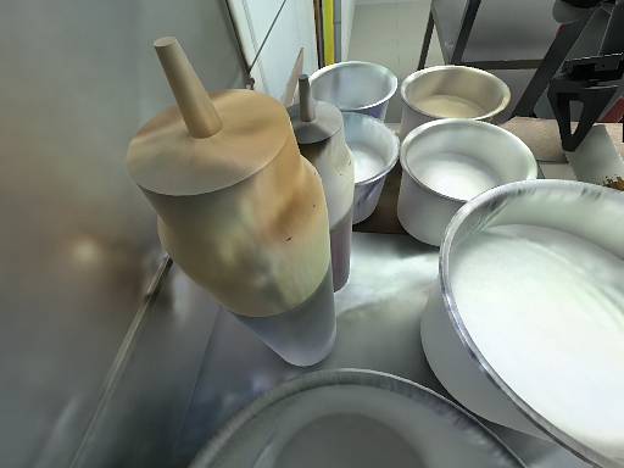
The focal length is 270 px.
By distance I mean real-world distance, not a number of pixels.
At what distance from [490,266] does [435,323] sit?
0.201ft

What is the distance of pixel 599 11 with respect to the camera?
652mm

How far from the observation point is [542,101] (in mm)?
831

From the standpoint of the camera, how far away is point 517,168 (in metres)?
0.27

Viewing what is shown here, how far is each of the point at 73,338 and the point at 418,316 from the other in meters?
0.28

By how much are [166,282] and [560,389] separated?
277 mm

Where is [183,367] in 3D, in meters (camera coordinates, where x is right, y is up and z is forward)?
(-0.117, -0.122, 0.242)

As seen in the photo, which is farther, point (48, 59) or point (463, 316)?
point (463, 316)

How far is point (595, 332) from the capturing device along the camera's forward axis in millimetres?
173

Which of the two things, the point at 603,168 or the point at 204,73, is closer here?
the point at 204,73

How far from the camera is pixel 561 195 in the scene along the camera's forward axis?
194 millimetres

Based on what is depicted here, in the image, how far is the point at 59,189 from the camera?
0.13 metres

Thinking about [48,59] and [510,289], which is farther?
[510,289]

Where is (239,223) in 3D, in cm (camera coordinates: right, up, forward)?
(-2.1, 0.3, 7.7)

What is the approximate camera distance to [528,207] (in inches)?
8.14

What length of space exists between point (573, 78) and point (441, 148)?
0.566 ft

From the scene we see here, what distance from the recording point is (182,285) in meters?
0.23

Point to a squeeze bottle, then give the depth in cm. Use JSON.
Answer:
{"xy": [299, 338], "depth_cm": 16.7}
